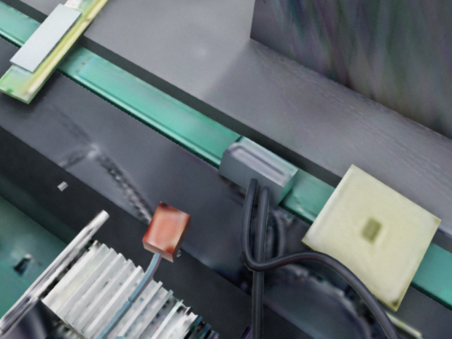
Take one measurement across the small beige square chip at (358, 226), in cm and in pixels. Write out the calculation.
Real span ≈ 4.0 cm
Endpoints: (325, 204), (418, 266)
Span in the image = sqrt((418 - 325)^2 + (266 - 204)^2) = 112 px
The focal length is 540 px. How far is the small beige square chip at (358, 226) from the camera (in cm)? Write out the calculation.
Depth = focal length * real span / span in the image = 540 * 4.0 / 112 = 19.3 cm
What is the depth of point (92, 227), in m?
0.212
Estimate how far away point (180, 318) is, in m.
0.198
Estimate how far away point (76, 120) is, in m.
0.235
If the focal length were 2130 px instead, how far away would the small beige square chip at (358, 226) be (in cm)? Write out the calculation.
Depth = focal length * real span / span in the image = 2130 * 4.0 / 112 = 76.1 cm
